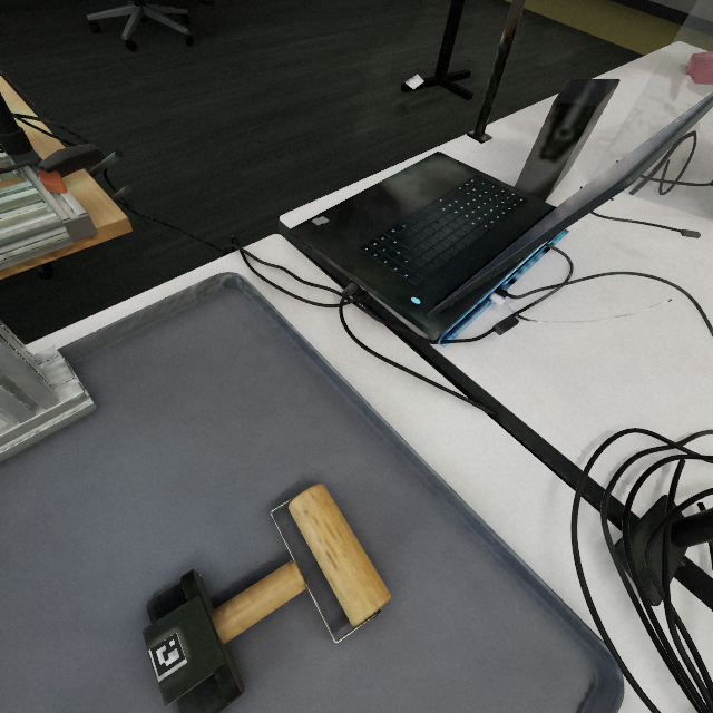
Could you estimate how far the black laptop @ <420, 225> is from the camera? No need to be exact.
approximately 0.66 meters

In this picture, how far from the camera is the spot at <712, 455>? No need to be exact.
approximately 0.49 meters

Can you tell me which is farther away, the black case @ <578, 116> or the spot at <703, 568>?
the black case @ <578, 116>

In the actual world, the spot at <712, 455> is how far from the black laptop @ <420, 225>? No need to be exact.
approximately 0.49 meters

